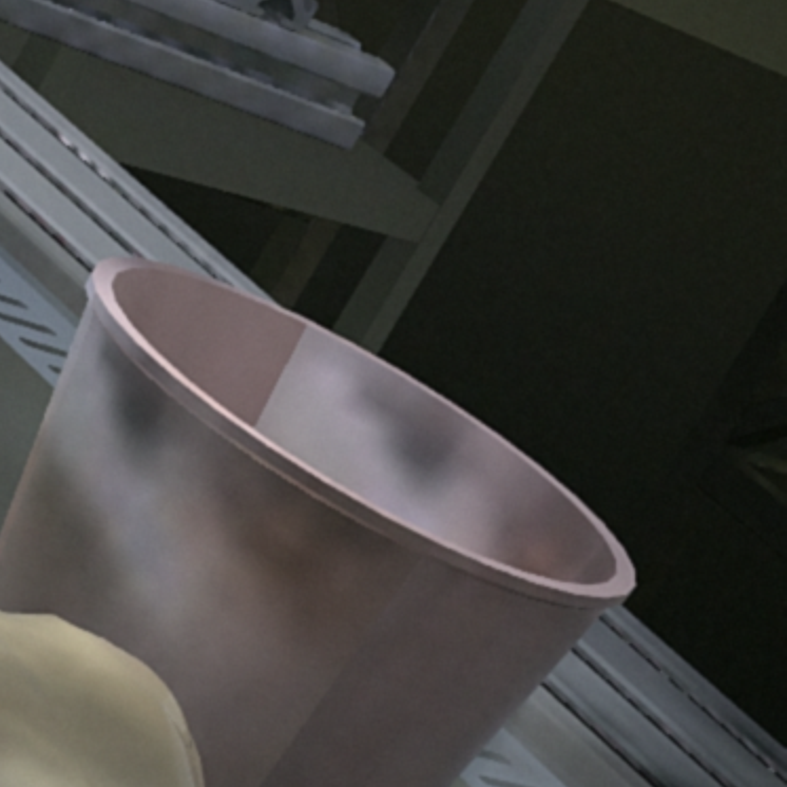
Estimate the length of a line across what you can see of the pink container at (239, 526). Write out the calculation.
True size ≈ 8.2 cm
Edges: (60, 373), (477, 755)
Size in the image = √((477 − 60)² + (755 − 373)²) = 566 px
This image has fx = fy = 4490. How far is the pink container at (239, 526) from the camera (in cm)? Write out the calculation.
Distance = focal length × true size ÷ size in the image = 4490 × 8.2 ÷ 566 = 65.0 cm
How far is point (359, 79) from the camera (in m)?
1.419
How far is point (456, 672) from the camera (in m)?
0.640
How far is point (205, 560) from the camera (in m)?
0.633
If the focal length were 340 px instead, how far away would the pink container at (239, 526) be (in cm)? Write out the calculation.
Distance = focal length × true size ÷ size in the image = 340 × 8.2 ÷ 566 = 4.9 cm
